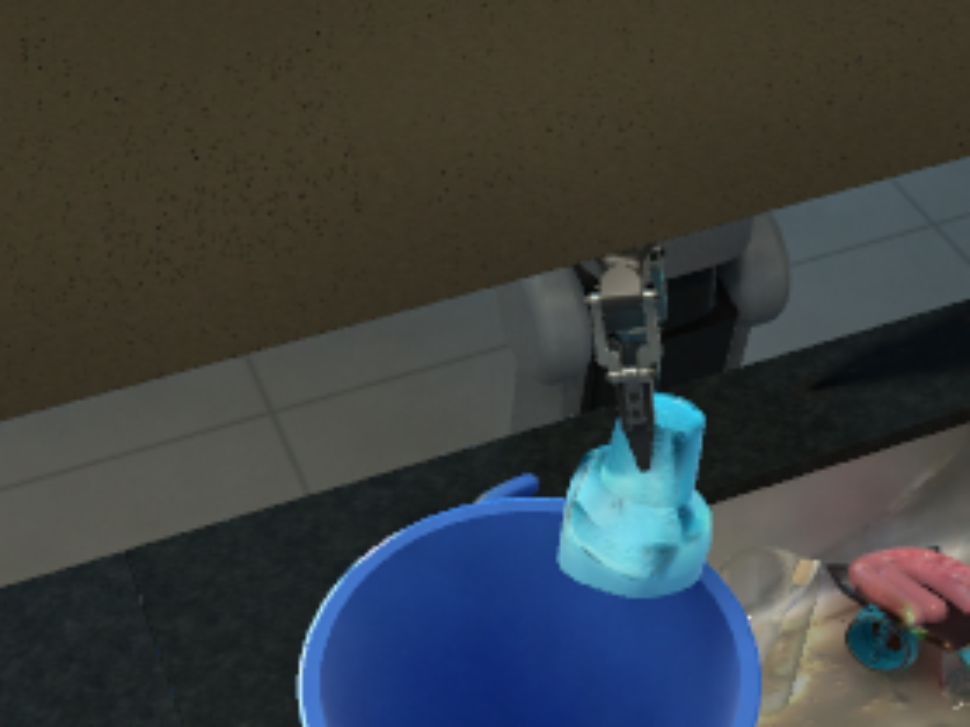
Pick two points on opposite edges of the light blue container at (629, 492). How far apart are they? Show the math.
Real size ≈ 8.4 cm
Edge pixels: (570, 484), (705, 504)
Apparent size = sqrt((705 - 570)^2 + (504 - 484)^2) = 136 px
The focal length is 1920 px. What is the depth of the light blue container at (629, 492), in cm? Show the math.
Distance = focal length * real size / apparent size = 1920 * 8.4 / 136 = 118.6 cm
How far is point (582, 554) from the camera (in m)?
1.148
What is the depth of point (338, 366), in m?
3.080
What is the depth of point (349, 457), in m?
2.922
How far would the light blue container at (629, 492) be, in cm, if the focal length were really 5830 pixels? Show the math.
Distance = focal length * real size / apparent size = 5830 * 8.4 / 136 = 360.1 cm
